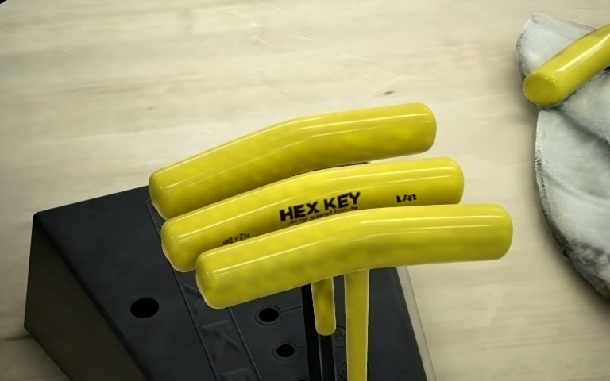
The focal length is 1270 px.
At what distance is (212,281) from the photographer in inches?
11.94

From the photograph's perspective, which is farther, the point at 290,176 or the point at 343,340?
the point at 343,340

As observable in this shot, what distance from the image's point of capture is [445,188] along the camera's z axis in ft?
1.073

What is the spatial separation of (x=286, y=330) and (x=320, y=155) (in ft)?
0.335

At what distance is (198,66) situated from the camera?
27.85 inches

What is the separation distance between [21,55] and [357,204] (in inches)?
18.63

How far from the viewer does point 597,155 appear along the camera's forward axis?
1.803 feet

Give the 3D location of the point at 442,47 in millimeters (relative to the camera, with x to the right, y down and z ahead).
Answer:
(75, -78, 696)

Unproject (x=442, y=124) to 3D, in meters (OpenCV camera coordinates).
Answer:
(0.066, -0.032, 0.612)

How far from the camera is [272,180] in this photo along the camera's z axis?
1.085ft

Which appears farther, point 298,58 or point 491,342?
point 298,58

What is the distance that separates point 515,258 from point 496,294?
2.7 centimetres

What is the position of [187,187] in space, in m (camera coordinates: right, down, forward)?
(-0.030, -0.001, 0.322)

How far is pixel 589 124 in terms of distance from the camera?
0.578 meters

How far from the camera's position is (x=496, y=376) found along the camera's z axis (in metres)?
0.437

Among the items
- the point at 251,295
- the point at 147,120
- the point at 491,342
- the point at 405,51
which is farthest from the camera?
the point at 405,51

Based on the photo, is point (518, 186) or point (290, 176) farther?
point (518, 186)

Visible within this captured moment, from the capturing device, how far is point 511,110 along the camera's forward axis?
618mm

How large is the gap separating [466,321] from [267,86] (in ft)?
0.799

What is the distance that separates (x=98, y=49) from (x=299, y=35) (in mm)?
119

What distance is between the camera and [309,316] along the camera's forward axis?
36.2 centimetres

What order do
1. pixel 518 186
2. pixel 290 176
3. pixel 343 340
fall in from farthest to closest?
pixel 518 186 > pixel 343 340 > pixel 290 176

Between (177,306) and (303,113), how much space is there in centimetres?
22.9
